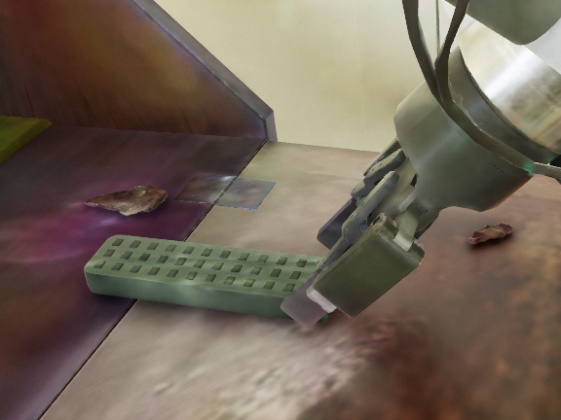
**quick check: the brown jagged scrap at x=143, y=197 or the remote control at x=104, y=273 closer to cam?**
the remote control

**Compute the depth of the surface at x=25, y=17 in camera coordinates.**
about 784 millimeters

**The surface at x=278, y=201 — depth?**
about 668 millimeters

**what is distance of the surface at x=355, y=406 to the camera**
about 479 millimeters

